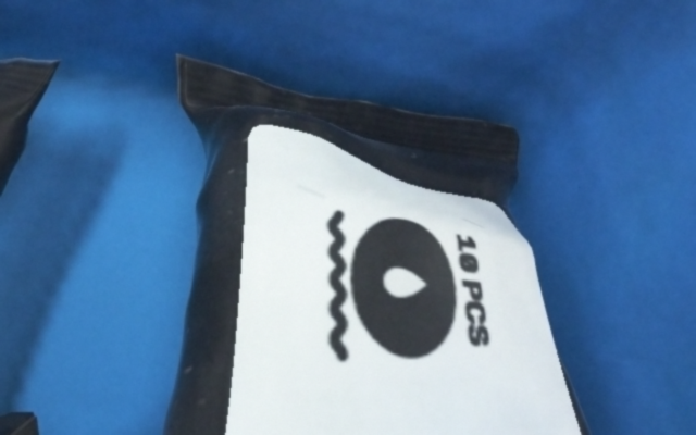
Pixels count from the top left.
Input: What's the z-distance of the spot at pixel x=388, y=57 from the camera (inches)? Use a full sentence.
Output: The spot at pixel x=388, y=57 has a depth from the camera of 4.1 inches.
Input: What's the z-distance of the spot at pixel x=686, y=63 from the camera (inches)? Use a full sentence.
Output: The picture puts the spot at pixel x=686, y=63 at a depth of 3.4 inches.
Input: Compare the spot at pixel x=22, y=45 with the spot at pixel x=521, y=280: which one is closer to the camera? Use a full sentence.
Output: Looking at the spot at pixel x=22, y=45 and the spot at pixel x=521, y=280, what sits nearer the lens is the spot at pixel x=521, y=280.
